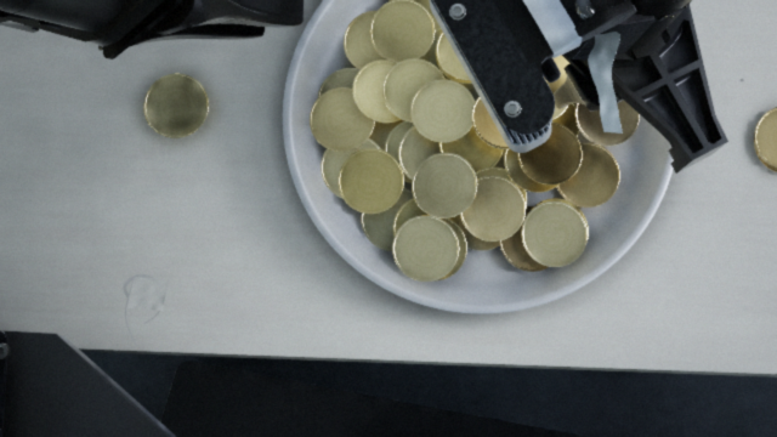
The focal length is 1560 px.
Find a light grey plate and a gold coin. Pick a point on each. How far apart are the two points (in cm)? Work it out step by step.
Light grey plate: pixel (640, 168), depth ≈ 79.7 cm
Gold coin: pixel (584, 193), depth ≈ 79.5 cm
Difference in the image plane ≈ 3.2 cm
Depth difference = 79.7 - 79.5 = 0.2 cm
Distance = √(difference in the image plane² + depth difference²) = √(3.2² + 0.2²) = 3.2 cm
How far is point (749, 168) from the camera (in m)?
0.801
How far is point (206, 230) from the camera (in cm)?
80.0
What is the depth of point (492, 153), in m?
0.795
